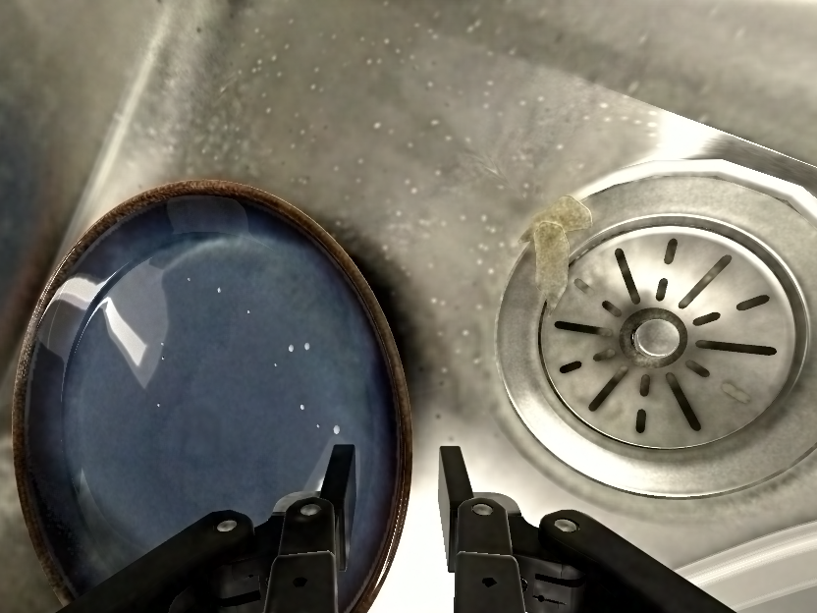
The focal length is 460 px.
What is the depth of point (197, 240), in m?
0.22
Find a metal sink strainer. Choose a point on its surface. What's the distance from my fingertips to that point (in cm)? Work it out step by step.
Where the fingertips would meet: pixel (396, 472), depth ~ 15.9 cm
Metal sink strainer: pixel (666, 373), depth ~ 18.2 cm
Ahead = object depth - fingertip depth = 18.2 - 15.9 = 2.3 cm
Right of the fingertips ~ 10.6 cm
Down from the fingertips ~ -3.3 cm
Distance = sqrt(ahead**2 + right**2 + down**2) = sqrt(2.3**2 + 10.6**2 + (-3.3)**2) = 11.3 cm
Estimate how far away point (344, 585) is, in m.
0.18
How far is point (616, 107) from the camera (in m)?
0.17
